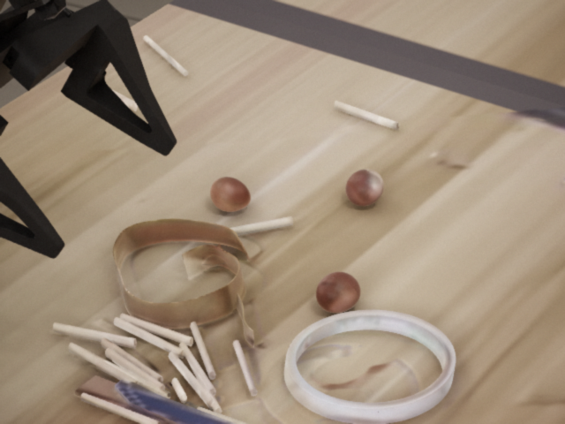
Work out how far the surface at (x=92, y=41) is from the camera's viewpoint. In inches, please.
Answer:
45.6
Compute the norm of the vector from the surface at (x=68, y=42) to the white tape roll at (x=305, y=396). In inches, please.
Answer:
9.1
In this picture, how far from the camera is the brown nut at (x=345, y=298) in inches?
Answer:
46.3
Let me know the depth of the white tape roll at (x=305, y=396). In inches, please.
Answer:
43.6
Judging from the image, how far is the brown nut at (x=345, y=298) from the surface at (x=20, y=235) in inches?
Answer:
7.5
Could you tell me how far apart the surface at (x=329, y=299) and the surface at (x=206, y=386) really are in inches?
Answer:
3.8
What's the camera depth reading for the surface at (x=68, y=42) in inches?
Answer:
44.7
